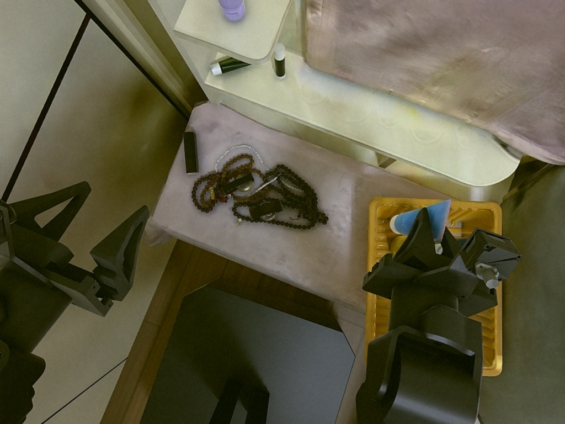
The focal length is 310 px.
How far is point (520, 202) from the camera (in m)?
0.506
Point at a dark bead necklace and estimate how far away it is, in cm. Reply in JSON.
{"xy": [313, 215], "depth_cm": 54.9}
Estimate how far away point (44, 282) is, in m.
0.229
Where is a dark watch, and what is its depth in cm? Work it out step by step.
Pixel: (271, 210)
Opposite edges: (248, 209), (281, 210)
Apparent span = √((281 - 248)² + (210 - 209)²) = 33 px
True span ≈ 5.7 cm
Distance from the camera = focal length × true span / apparent span = 310 × 5.7 / 33 = 53.5 cm
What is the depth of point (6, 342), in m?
0.216
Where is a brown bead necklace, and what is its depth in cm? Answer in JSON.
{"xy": [235, 173], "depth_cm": 56.4}
